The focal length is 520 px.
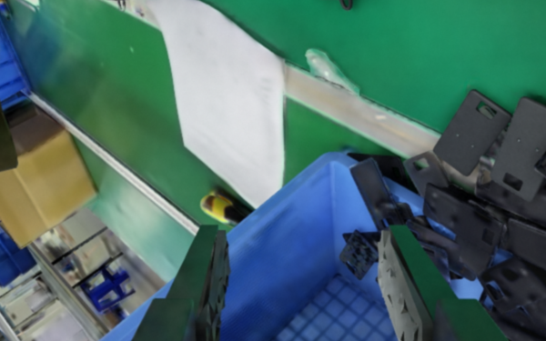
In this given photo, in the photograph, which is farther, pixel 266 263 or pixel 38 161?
pixel 38 161

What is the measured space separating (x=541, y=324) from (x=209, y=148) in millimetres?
486

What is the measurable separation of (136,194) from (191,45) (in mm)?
595

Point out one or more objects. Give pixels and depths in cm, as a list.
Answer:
- clear plastic scrap (313, 55): 47.4 cm
- black housing cover (461, 139): 39.4 cm
- white paper sheet (226, 73): 59.5 cm

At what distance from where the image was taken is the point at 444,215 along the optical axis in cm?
41.1

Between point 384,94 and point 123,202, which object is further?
point 123,202

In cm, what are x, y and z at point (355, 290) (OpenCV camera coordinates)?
(9.4, 13.7, 59.2)

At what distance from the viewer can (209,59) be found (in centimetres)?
60.4

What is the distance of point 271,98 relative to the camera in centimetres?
55.5

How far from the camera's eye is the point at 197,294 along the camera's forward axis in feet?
0.332

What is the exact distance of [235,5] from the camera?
523mm

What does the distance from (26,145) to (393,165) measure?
41.14 inches

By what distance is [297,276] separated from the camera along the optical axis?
54.3cm

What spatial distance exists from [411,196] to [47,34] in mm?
837

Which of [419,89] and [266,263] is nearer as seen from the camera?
[419,89]

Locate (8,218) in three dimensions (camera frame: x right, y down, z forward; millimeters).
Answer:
(-634, 116, 1250)

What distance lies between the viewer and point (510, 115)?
1.176 feet

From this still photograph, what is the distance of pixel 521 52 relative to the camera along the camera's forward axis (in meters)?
0.332
